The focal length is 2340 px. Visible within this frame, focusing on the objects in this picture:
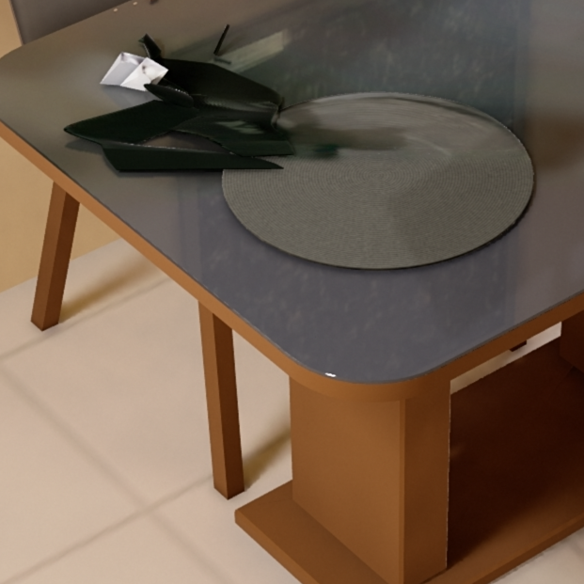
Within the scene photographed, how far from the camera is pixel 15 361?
12.592 feet

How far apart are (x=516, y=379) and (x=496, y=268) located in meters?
1.00

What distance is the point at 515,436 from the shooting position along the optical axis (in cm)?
361.8

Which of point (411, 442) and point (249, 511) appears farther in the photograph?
point (249, 511)

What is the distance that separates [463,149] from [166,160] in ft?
1.22

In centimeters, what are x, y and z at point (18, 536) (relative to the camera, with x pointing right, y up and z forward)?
(-41.0, -36.7, 351.3)

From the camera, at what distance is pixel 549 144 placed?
2941 millimetres

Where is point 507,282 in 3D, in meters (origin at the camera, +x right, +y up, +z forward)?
(0.251, 0.011, 2.720)

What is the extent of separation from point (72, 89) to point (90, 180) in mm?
209

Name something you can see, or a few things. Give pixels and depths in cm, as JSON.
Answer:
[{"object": "grey round placemat", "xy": [365, 165], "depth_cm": 291.0}, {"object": "crumpled white paper", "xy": [129, 73], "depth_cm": 305.5}]

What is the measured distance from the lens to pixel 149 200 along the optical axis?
9.400ft

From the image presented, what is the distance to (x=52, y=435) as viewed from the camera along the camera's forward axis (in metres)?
3.69

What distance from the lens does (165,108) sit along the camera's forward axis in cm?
300.8

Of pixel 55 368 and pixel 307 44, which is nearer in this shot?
pixel 307 44

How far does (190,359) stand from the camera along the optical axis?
12.569ft

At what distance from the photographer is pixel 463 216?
2819mm

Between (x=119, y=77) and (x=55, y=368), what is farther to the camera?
(x=55, y=368)

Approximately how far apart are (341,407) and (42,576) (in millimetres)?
535
